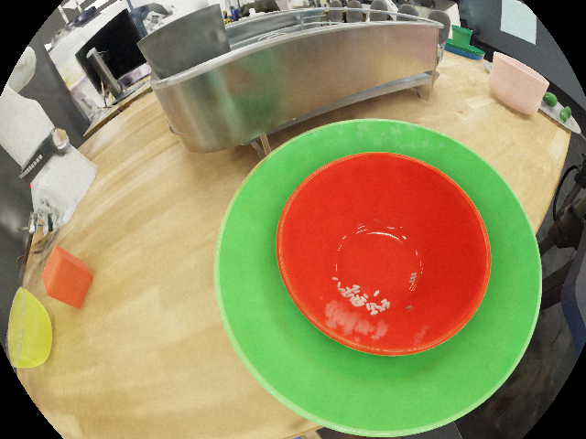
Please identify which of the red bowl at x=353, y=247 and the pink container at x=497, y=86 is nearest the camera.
the red bowl
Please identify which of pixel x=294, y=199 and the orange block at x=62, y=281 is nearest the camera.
pixel x=294, y=199
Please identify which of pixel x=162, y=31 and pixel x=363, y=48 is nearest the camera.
pixel x=162, y=31
